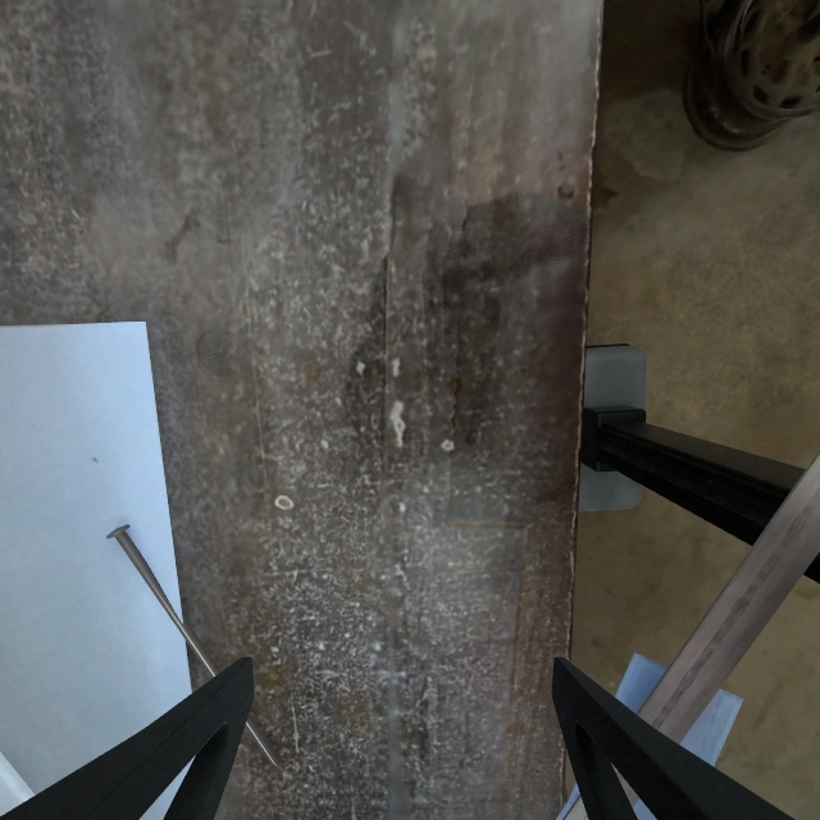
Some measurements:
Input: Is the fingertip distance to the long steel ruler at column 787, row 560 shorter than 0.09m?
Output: no
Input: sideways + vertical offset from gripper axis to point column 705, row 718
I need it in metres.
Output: right 0.176m, down 0.117m
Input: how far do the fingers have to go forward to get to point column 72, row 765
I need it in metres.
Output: 0.072m
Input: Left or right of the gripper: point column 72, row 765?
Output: left
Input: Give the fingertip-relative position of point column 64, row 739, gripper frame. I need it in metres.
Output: left 0.188m, down 0.115m, forward 0.072m
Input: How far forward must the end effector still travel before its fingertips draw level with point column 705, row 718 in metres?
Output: 0.085m
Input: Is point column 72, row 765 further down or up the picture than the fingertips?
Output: down
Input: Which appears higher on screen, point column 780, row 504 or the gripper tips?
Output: point column 780, row 504
